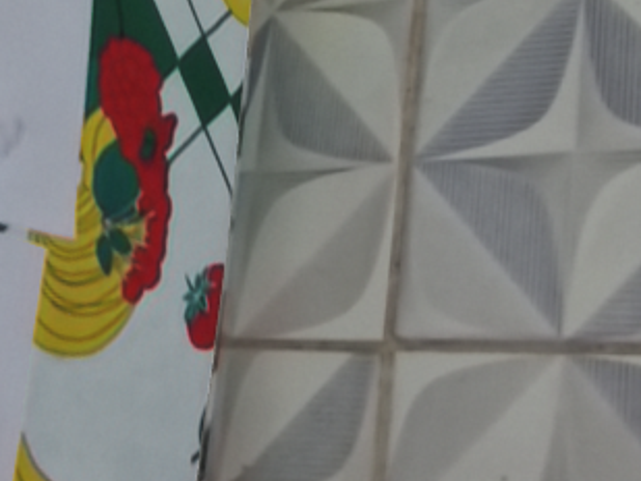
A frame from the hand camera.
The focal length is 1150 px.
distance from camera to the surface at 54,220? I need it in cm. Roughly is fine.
51
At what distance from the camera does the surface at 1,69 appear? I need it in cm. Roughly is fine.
48
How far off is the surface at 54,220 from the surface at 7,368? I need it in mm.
67
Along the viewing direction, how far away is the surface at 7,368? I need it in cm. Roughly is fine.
48
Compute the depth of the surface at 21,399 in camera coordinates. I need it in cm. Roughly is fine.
49
